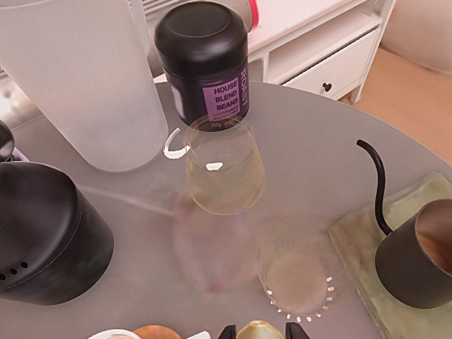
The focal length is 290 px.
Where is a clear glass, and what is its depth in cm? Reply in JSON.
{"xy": [219, 184], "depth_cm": 29.5}
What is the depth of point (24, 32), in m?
0.212
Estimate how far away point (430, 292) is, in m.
0.248
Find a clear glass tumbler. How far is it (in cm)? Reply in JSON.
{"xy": [316, 264], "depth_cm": 31.4}
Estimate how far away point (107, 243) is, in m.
0.305
